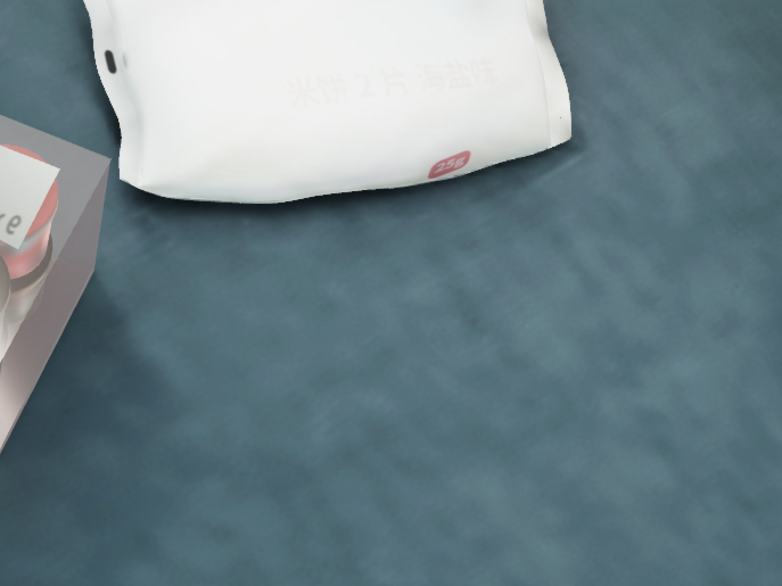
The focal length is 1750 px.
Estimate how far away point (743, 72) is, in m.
0.71
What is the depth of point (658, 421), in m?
0.62
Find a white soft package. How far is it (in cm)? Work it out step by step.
Position in the image: (336, 41)
Edge pixels: (107, 92), (549, 37)
Size in the image = sqrt((549 - 107)**2 + (92 - 37)**2) = 445 px
True size ~ 16.9 cm
Distance from the camera = focal length * true size / size in the image = 1750 * 16.9 / 445 = 66.5 cm
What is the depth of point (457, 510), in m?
0.59
